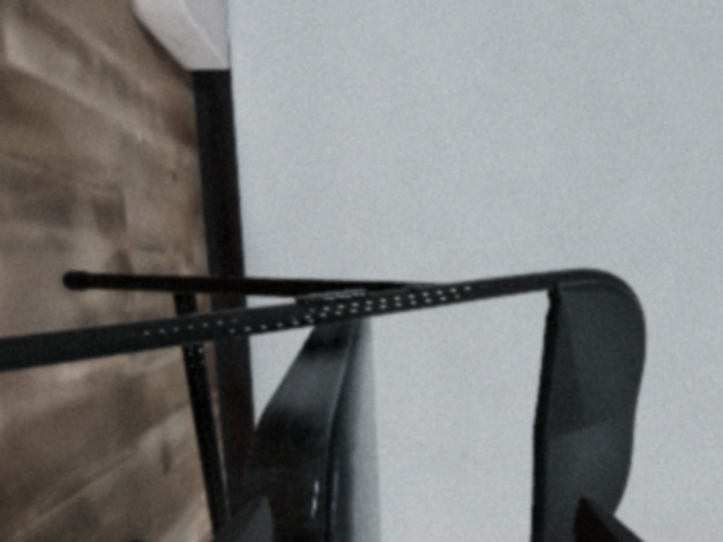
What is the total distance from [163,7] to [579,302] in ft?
2.686

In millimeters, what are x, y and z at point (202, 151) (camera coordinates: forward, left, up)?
(1107, 335, 241)

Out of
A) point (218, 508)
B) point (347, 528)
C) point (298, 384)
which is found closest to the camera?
point (347, 528)

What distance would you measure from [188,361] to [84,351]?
0.296m

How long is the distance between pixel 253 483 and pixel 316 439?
0.033m

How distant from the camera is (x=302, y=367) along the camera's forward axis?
29.7 centimetres

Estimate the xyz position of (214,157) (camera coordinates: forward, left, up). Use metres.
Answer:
(1.103, 0.309, 0.228)

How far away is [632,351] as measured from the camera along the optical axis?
0.580m

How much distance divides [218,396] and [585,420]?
0.827m

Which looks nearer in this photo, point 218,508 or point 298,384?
point 298,384

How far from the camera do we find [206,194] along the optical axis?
1.104 m

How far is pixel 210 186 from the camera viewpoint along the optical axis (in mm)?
1103

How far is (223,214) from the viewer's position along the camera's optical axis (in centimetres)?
109.9

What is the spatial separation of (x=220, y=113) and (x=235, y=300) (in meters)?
0.403

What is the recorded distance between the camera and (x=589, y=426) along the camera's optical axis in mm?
580

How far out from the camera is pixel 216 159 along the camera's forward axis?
1.103 m

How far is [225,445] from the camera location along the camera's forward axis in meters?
1.087

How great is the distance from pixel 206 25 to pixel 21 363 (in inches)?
33.14

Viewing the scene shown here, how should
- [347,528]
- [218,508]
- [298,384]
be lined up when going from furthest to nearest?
1. [218,508]
2. [298,384]
3. [347,528]

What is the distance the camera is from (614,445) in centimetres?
59.8

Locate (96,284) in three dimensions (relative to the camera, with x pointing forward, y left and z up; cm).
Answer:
(62.6, 32.7, -2.7)
